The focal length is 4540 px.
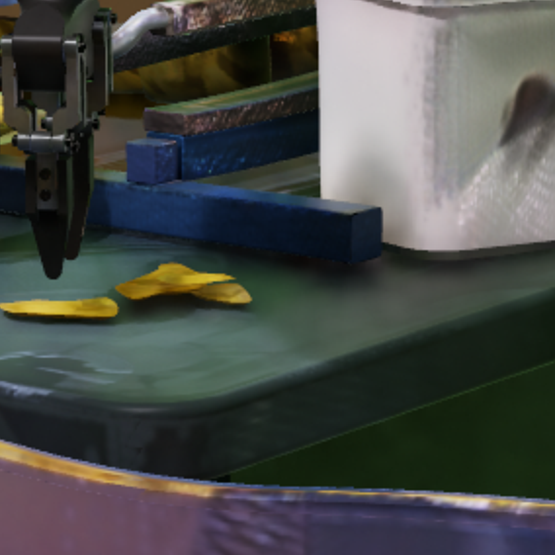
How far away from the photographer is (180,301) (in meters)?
2.199

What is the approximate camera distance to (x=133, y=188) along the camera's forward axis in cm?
234.6

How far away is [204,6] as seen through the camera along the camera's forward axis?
2369 millimetres

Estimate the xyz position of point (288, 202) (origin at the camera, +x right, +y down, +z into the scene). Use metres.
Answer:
(0.005, -0.038, 2.287)

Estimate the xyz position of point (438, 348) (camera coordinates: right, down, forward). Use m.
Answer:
(0.076, 0.034, 2.143)

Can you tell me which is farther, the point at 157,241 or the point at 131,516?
the point at 157,241

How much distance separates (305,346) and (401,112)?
0.206 meters

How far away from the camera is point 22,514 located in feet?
6.157

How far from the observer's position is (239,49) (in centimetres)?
260.3

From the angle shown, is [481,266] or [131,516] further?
[481,266]

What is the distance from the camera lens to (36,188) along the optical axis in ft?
6.977

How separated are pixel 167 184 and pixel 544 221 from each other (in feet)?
0.649

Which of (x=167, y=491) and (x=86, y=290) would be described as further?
(x=86, y=290)

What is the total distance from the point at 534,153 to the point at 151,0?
1.273ft

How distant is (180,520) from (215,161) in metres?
0.555

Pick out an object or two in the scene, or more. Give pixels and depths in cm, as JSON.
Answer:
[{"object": "thin yellow slice", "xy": [45, 307], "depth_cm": 217.3}, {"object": "white plastic container", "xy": [485, 157], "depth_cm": 226.8}]

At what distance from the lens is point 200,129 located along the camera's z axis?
2.358 metres

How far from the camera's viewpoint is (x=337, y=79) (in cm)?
231.8
